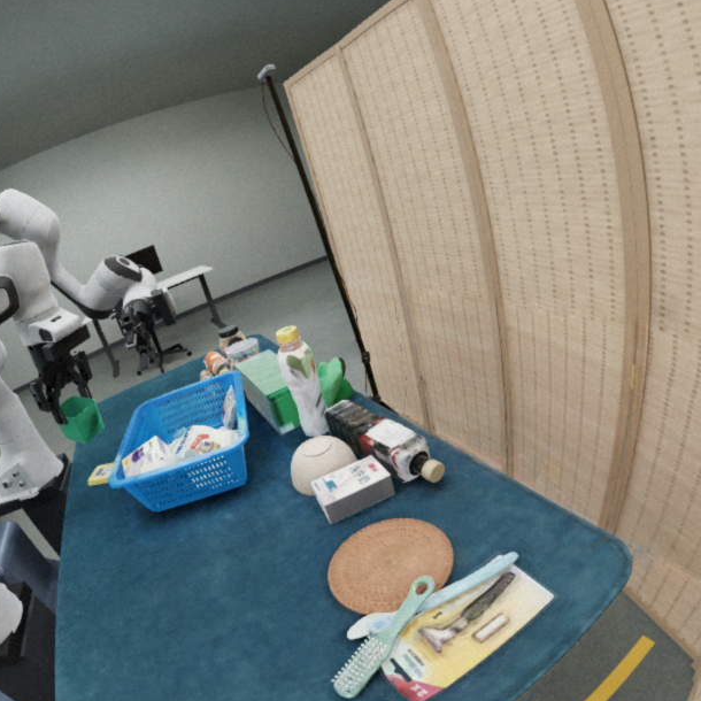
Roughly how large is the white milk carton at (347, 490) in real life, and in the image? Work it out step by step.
Physical size: about 10.7 cm
Endpoints: (319, 503), (388, 473)
Size in the image = sqrt((388 - 319)^2 + (503 - 473)^2) = 75 px
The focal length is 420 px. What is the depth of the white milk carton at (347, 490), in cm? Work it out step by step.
Distance from the camera = focal length * physical size / size in the image = 420 * 10.7 / 75 = 59.9 cm
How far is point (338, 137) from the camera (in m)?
1.549
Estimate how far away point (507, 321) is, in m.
1.154
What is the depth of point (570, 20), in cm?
52.5
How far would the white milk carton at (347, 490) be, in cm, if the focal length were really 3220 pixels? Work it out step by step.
Distance from the camera = focal length * physical size / size in the image = 3220 * 10.7 / 75 = 459.4 cm
